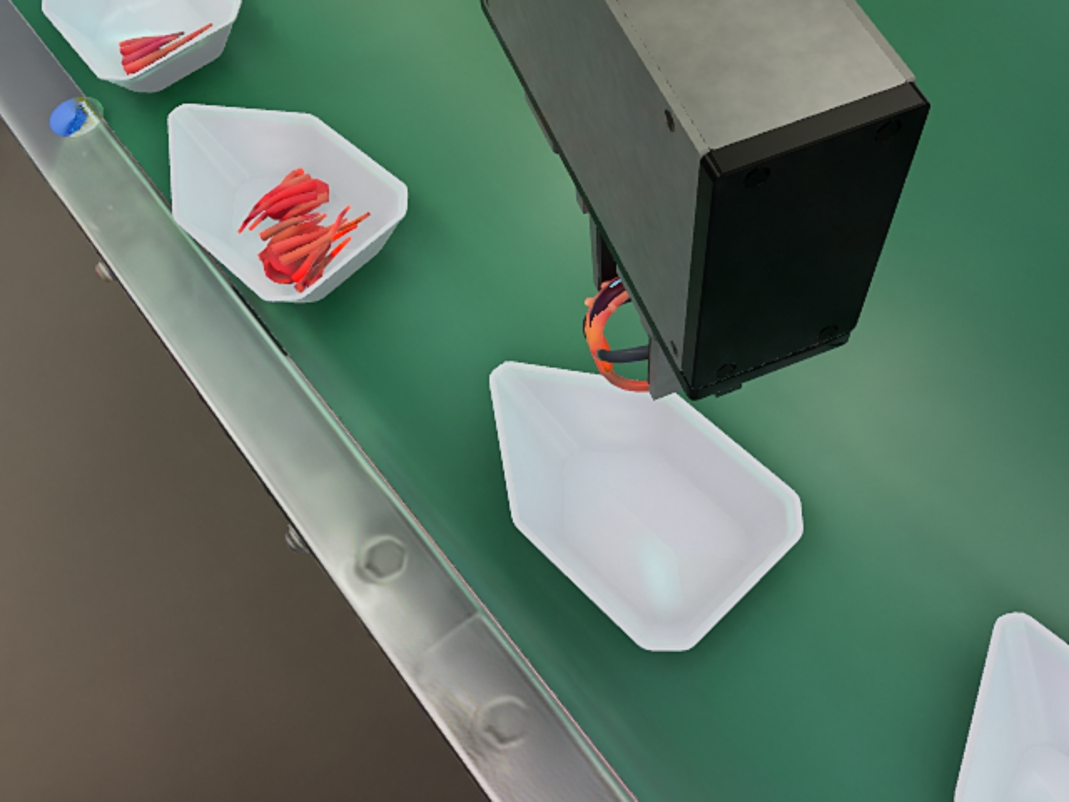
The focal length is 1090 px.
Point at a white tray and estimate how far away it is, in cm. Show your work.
Pixel: (695, 533)
Edges: (502, 362), (743, 594)
Apparent span = √((743 − 502)² + (594 − 362)²) = 335 px
True span ≈ 13.2 cm
Distance = focal length × true span ÷ apparent span = 1090 × 13.2 ÷ 335 = 42.9 cm
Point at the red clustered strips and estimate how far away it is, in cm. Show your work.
Pixel: (298, 186)
Edges: (240, 227), (320, 180)
Apparent span = √((320 − 240)² + (227 − 180)²) = 93 px
True span ≈ 4.4 cm
Distance = focal length × true span ÷ apparent span = 1090 × 4.4 ÷ 93 = 51.6 cm
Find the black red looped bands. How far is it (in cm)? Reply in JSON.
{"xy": [605, 298], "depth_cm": 37.0}
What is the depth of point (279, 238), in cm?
49.1
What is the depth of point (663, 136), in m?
0.212
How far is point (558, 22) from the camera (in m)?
0.256
